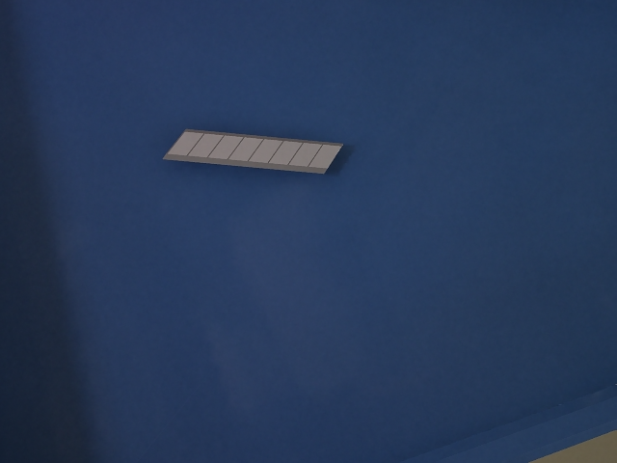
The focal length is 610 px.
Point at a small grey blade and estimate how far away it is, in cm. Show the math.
Position in the image: (210, 142)
Endpoints: (173, 144), (333, 158)
Size in the image = √((333 - 173)² + (158 - 144)²) = 161 px
Real size ≈ 4.0 cm
Distance from the camera = focal length × real size / size in the image = 610 × 4.0 / 161 = 15.2 cm
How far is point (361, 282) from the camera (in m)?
0.145
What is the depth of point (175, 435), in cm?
12.8
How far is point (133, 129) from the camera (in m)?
0.156
